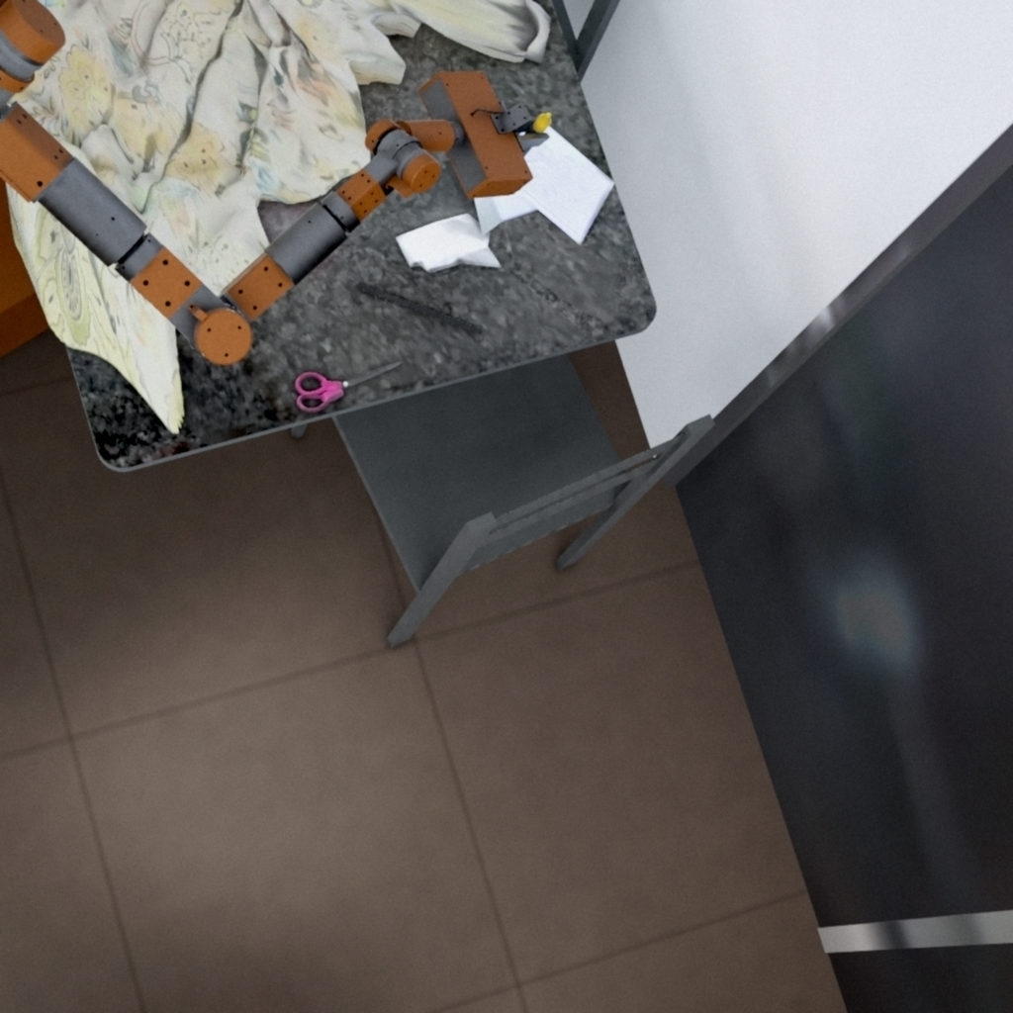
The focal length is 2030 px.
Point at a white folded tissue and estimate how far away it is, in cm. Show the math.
Pixel: (435, 253)
Endpoints: (407, 261), (488, 238)
Size in pixels = √((488 - 407)² + (261 - 238)²) = 84 px
Actual size ≈ 12.0 cm
Distance from the camera = focal length × actual size / size in pixels = 2030 × 12.0 / 84 = 290.0 cm
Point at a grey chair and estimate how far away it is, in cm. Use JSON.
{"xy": [448, 451], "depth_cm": 307.1}
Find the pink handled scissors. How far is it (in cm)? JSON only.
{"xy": [337, 387], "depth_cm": 274.4}
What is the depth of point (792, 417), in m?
2.995
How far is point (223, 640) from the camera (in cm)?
341.0
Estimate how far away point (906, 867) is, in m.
3.020
